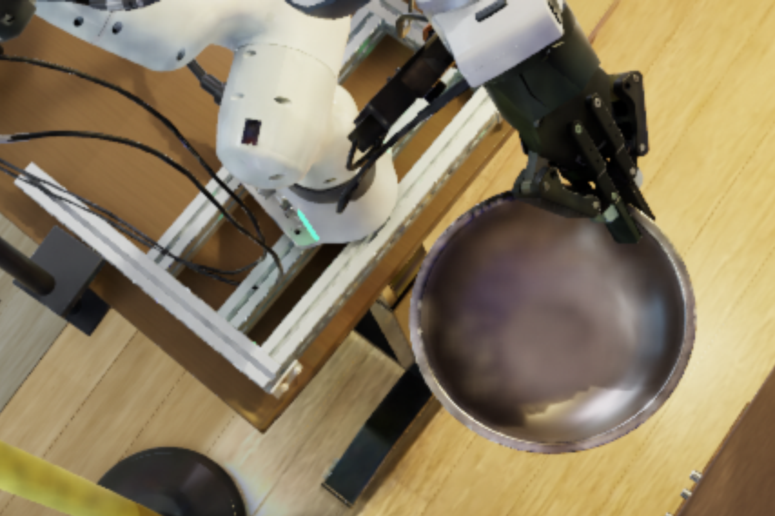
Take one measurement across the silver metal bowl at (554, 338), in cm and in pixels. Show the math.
Physical size ≈ 19.6 cm
Opposite edges: (410, 310), (694, 338)
Apparent size = √((694 - 410)² + (338 - 310)²) = 285 px
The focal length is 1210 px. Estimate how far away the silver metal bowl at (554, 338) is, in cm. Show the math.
Distance = focal length · physical size / apparent size = 1210 · 19.6 / 285 = 83.2 cm
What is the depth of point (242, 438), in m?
2.441
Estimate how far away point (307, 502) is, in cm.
238.1
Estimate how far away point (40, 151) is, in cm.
172.1
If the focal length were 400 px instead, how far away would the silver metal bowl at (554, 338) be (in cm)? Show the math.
Distance = focal length · physical size / apparent size = 400 · 19.6 / 285 = 27.5 cm
